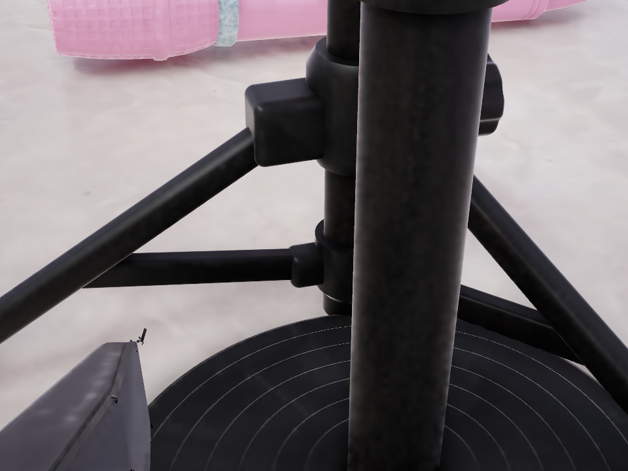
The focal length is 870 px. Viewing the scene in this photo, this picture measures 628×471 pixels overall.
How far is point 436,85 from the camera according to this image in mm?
105

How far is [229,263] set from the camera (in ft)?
0.625

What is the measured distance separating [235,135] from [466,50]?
8.2cm

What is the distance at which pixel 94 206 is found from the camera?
0.862ft

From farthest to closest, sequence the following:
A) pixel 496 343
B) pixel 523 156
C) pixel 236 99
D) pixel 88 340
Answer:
pixel 236 99 > pixel 523 156 > pixel 88 340 > pixel 496 343

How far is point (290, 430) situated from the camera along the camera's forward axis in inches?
6.62

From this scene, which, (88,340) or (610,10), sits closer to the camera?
(88,340)

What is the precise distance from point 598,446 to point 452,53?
97 millimetres

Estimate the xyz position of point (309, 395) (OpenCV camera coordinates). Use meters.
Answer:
(-0.001, 0.032, 0.176)

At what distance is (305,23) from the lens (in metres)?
0.350

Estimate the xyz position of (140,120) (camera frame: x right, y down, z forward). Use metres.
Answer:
(-0.061, -0.041, 0.310)

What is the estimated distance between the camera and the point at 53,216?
25.8 centimetres

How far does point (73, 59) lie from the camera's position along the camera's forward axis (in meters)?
0.354

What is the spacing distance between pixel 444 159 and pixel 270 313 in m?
0.118

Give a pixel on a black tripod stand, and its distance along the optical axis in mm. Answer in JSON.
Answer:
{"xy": [313, 107], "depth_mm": 171}

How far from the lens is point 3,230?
25.2 cm

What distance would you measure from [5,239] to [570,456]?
16.5 cm

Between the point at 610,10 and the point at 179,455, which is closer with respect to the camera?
the point at 179,455
